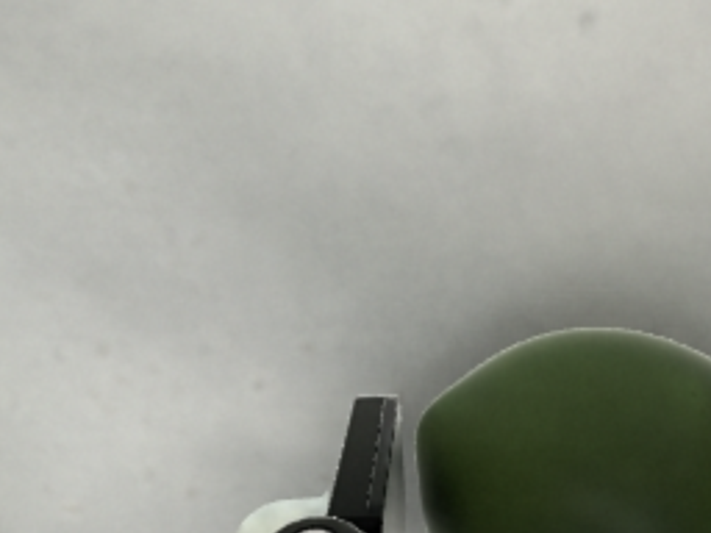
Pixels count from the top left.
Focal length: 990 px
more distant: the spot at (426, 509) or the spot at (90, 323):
The spot at (90, 323).
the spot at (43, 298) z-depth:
19 centimetres.
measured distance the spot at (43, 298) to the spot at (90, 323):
1 centimetre.
